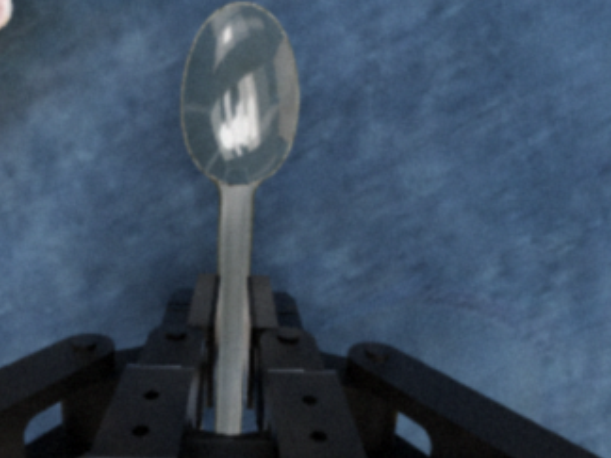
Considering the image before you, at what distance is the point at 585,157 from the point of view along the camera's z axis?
190mm

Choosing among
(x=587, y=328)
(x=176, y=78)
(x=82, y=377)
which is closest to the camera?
(x=82, y=377)

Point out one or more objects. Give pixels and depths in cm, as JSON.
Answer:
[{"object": "clear plastic spoon", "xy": [244, 40], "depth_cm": 13.6}]

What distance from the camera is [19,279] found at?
0.175 meters

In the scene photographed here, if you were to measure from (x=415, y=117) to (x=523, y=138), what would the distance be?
0.119ft

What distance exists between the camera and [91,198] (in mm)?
171

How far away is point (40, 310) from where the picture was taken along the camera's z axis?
17.9cm

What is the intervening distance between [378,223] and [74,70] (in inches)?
4.30

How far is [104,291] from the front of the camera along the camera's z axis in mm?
181

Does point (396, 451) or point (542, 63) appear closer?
point (396, 451)

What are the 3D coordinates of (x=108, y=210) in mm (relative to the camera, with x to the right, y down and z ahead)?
(-66, -6, 173)

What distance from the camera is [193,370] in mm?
91

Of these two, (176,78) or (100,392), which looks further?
(176,78)

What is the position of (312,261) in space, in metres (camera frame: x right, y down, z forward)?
(0.001, 0.011, 0.188)

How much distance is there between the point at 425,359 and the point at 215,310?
0.104m

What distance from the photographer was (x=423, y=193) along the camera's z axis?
0.186 meters

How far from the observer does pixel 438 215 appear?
0.189 meters
